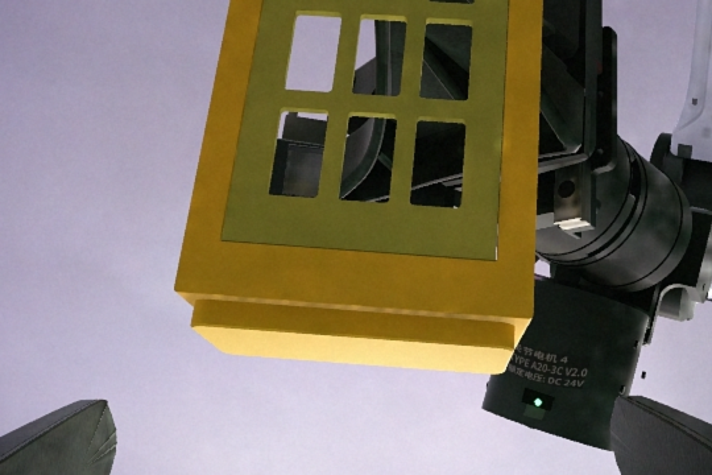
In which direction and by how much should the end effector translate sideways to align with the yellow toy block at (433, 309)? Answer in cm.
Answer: Right by 1.1 cm.
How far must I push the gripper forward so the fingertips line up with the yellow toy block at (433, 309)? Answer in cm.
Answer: 0.7 cm.
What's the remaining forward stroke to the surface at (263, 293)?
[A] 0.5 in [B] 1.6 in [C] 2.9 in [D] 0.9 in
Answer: A
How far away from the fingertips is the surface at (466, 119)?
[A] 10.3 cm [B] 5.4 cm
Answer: B
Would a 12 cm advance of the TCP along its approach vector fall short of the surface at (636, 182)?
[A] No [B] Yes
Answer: B
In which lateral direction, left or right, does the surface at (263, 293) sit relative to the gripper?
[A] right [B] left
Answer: B
